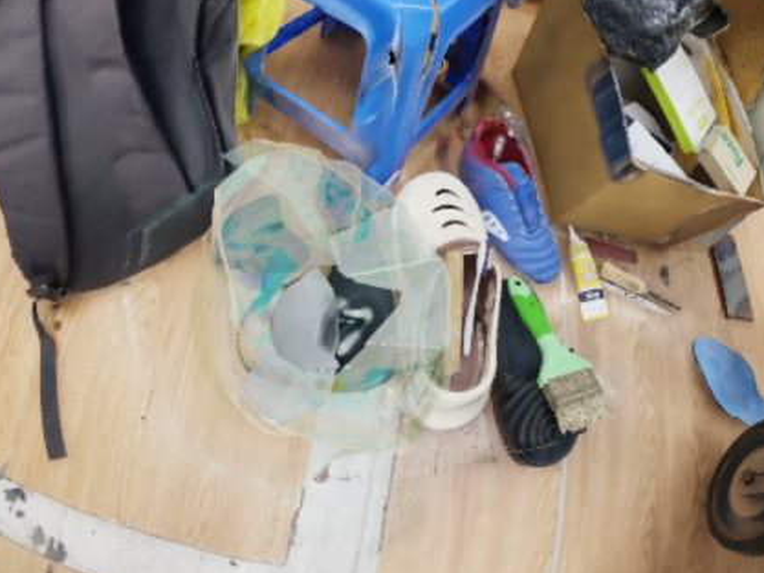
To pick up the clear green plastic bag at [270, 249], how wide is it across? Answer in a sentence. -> My estimate is 23.2 cm.
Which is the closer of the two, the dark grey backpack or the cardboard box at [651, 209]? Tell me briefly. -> the dark grey backpack
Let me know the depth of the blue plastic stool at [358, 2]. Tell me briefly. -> Roughly 39.2 cm.
